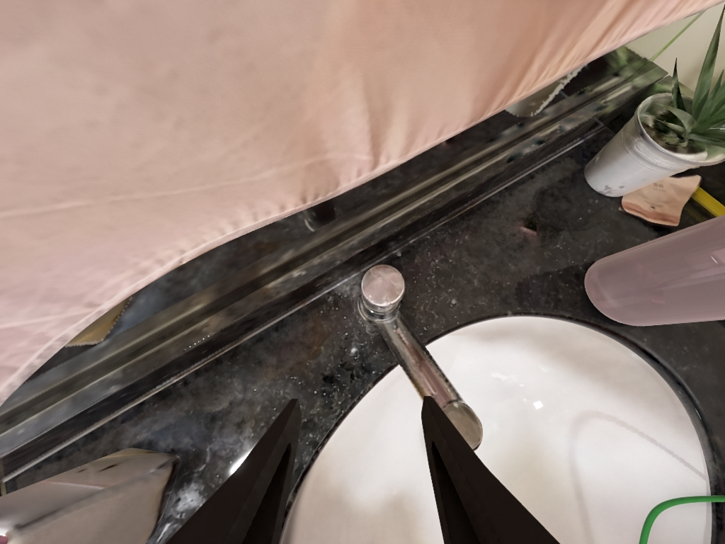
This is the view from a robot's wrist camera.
* **3D distance between the potted green plant at 656,146 and the green cord at 660,507:** 12.2 in
* **sensor-to-green cord at 660,507 distance:** 7.1 in
* **the chrome tap at 390,281 depth estimate:** 6.1 in
* **range to the yellow strip at 697,195:** 10.2 in
* **z offset the spot at pixel 662,127 from the spot at pixel 54,380:** 3.1 in
